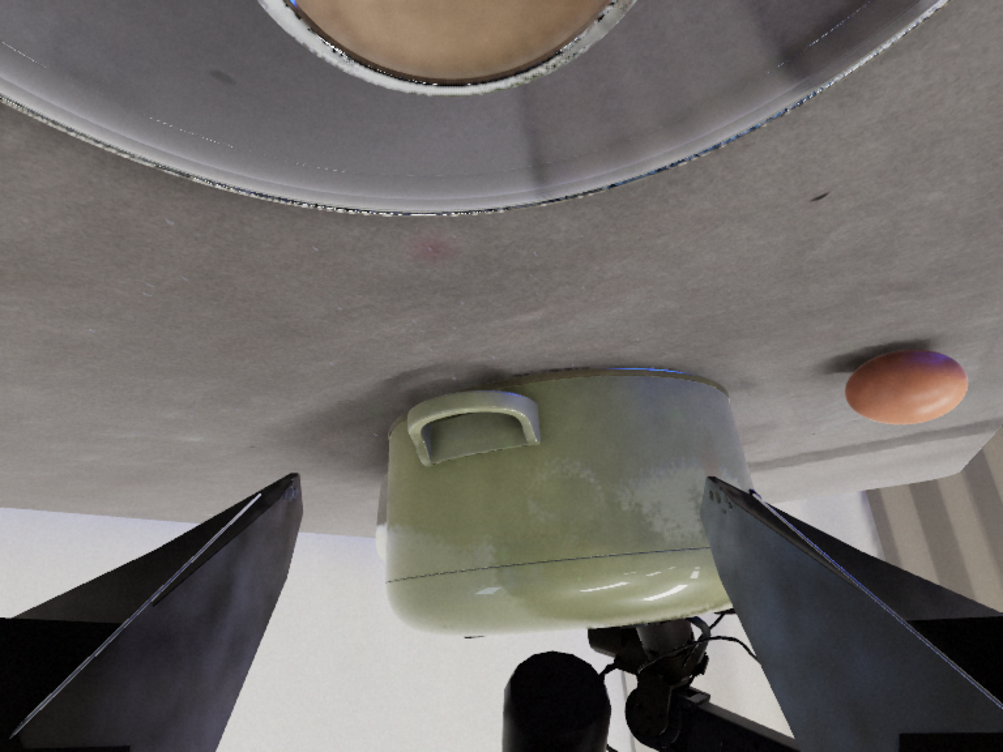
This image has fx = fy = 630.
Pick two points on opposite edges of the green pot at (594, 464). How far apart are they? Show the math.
Real span: about 23.0 cm
Edges: (377, 513), (754, 489)
Apparent span = sqrt((754 - 377)^2 + (513 - 489)^2) = 378 px
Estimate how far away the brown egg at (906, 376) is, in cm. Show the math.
Real span: about 4.2 cm
Edges: (906, 349), (906, 424)
Apparent span = 424 - 349 = 75 px
Distance = focal length * real span / apparent span = 630 * 4.2 / 75 = 35.3 cm
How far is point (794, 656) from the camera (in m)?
0.109
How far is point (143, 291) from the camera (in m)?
0.235
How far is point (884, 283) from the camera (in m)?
0.285
